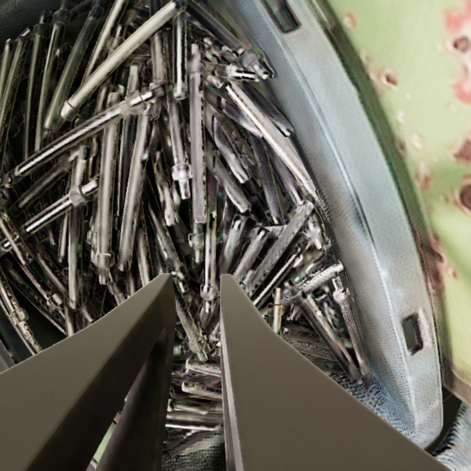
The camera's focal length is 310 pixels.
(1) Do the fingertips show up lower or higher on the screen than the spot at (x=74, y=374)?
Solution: higher
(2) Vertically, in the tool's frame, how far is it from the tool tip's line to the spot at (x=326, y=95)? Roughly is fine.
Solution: up: 5 cm
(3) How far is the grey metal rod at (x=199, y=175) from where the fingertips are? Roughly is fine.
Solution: 6 cm
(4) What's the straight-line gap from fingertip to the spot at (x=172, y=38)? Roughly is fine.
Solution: 11 cm
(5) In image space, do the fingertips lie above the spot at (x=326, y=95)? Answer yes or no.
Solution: no
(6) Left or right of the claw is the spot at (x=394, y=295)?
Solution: right
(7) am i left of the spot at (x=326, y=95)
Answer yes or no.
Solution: yes
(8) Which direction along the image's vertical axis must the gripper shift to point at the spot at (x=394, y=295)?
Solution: down
